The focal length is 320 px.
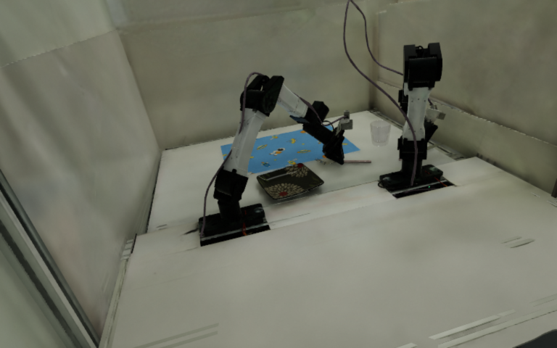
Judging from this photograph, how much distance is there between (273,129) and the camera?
1.694 m

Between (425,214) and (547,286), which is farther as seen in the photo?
(425,214)

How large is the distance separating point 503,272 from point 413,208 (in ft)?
0.941

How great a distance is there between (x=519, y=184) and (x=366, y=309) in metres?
0.695

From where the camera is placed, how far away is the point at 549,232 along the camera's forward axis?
80.2 cm

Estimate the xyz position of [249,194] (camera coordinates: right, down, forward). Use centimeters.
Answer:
(-10.4, 7.3, 113.7)

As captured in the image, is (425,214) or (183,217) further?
(183,217)

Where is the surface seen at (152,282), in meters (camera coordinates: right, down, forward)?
(-0.317, 0.273, 0.813)

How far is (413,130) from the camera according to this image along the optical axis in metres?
0.940

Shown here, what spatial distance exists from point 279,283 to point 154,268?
0.345 meters

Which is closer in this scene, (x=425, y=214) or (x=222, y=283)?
(x=222, y=283)

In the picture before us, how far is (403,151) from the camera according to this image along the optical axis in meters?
1.050

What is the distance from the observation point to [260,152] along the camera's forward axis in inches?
56.76

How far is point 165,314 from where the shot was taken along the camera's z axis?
2.365 ft

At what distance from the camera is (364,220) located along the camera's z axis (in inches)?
36.60

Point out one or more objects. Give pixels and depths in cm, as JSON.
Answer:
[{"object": "clear drinking cup", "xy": [381, 132], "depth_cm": 131.4}, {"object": "dark floral plate", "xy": [305, 178], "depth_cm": 116.8}]

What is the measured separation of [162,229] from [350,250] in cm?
57.8

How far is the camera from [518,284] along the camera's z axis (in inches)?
26.80
